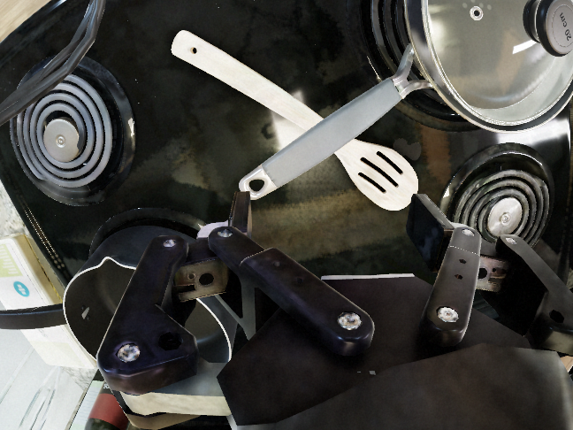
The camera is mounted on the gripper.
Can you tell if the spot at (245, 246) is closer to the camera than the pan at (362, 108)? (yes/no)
Yes.
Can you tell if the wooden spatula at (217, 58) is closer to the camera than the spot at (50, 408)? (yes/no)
Yes.
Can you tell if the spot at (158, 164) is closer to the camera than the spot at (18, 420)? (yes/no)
Yes.
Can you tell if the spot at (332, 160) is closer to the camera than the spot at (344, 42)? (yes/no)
No.
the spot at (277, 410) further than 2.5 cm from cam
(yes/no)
Yes.
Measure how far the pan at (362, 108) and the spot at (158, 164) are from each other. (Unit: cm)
22.8 cm.
